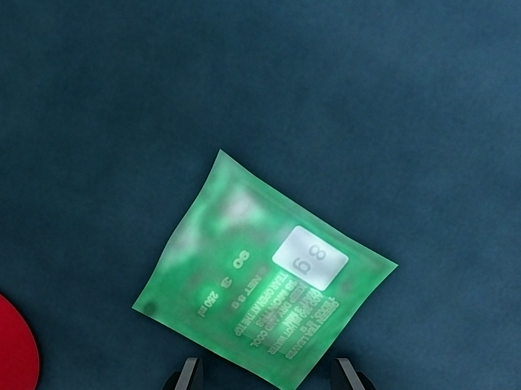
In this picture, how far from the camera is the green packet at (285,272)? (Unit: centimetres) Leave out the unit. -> 8.6
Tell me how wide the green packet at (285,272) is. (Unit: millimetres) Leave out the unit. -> 97
